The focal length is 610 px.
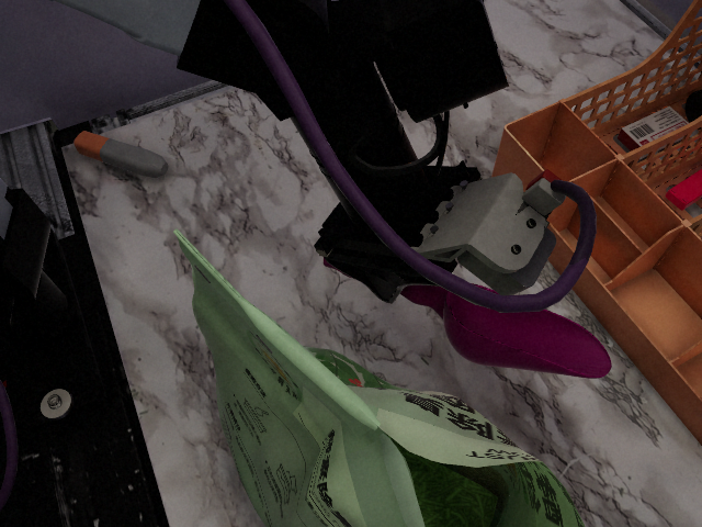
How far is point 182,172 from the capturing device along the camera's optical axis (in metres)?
0.67

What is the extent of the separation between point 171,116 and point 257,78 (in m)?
0.46

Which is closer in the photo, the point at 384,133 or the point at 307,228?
the point at 384,133

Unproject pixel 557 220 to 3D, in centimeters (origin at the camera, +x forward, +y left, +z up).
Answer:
(57.8, -19.5, 4.1)

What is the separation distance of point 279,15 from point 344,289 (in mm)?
341

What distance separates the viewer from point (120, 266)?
1.986ft

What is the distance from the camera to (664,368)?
0.49 metres

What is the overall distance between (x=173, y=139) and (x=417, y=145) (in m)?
0.27

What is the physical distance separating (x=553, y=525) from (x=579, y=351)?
17.2cm

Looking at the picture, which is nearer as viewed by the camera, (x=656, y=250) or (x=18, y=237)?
(x=18, y=237)

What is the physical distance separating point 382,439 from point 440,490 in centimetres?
19.7

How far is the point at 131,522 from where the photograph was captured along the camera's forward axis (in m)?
0.48

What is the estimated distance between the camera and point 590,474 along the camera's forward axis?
0.49 m

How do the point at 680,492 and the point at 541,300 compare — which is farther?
the point at 680,492

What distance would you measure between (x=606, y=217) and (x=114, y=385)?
459 mm

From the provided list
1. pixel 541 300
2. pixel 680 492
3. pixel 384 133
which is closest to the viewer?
pixel 541 300

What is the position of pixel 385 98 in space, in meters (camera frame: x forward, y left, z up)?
(0.351, -0.020, 0.094)

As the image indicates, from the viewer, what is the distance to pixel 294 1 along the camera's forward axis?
26.4 cm

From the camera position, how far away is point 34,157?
68.9 cm

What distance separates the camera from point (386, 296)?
1.600 ft

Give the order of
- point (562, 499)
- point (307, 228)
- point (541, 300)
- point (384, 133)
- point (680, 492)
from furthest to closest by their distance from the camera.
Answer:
point (307, 228) → point (680, 492) → point (384, 133) → point (562, 499) → point (541, 300)

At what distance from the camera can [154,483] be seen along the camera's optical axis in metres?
0.51

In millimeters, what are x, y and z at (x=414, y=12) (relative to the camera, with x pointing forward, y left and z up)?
(299, -31, 122)
